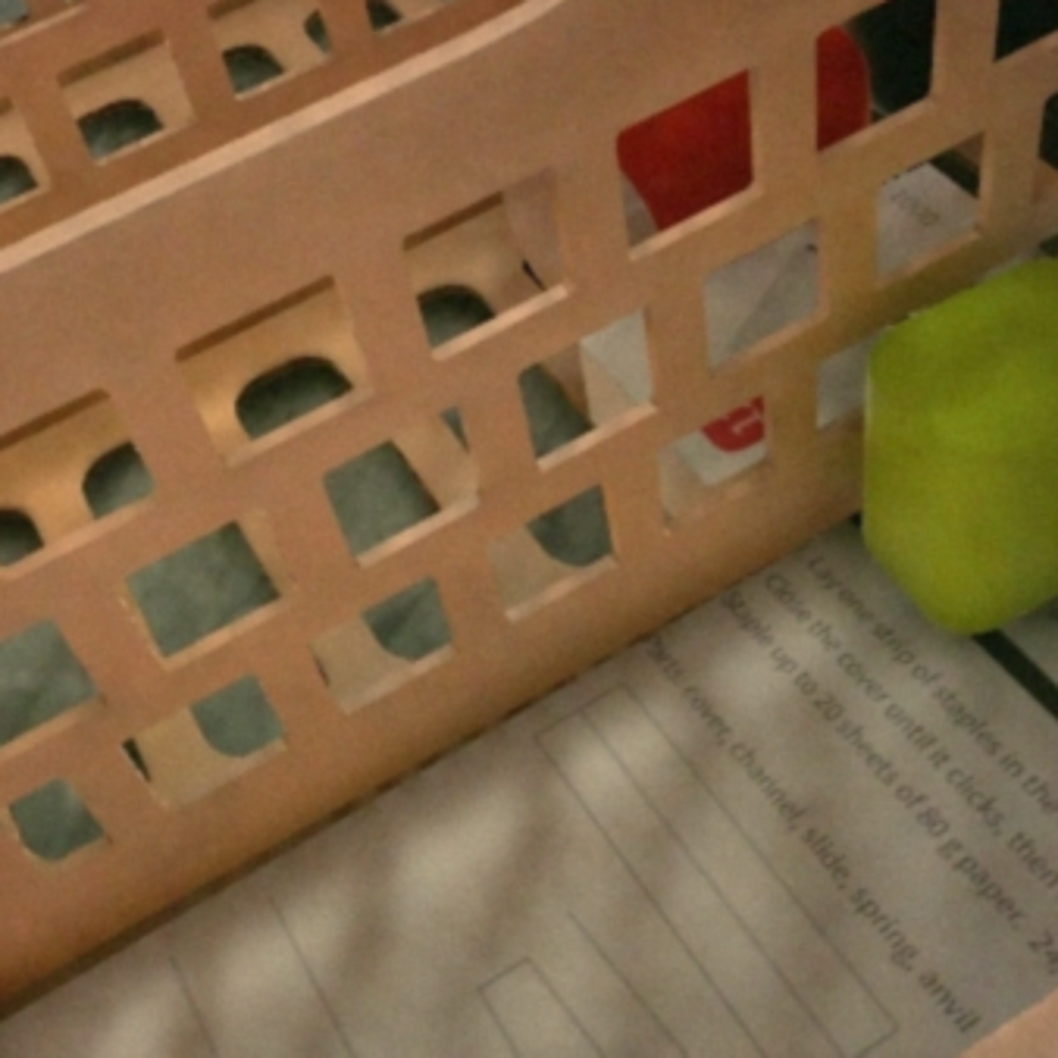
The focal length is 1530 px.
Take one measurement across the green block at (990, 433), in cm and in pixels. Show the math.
Physical size ≈ 4.1 cm
Edges: (940, 625), (1037, 260)
Apparent size = √((1037 - 940)² + (625 - 260)²) = 378 px
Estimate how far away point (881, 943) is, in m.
0.151
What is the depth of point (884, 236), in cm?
19.5
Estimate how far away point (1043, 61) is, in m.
0.150
